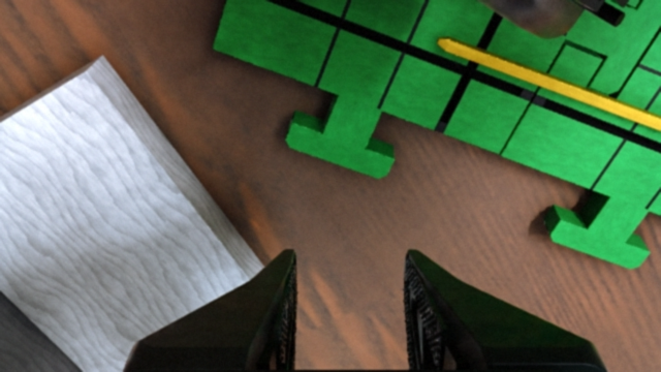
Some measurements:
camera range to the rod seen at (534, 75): 261mm.
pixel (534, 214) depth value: 316mm.
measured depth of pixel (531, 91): 269mm.
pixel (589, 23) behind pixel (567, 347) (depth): 151mm.
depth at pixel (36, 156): 288mm.
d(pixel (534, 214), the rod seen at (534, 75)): 82mm.
